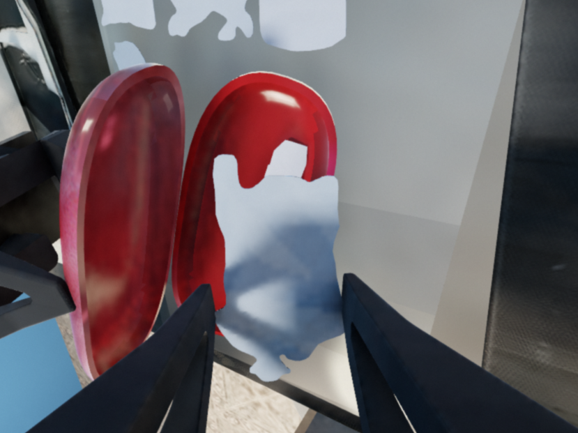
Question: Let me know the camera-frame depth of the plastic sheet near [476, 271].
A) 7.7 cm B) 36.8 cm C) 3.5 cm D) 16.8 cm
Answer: D)

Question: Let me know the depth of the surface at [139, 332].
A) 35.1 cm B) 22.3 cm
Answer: B)

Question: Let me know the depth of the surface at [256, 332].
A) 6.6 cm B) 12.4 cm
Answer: B)

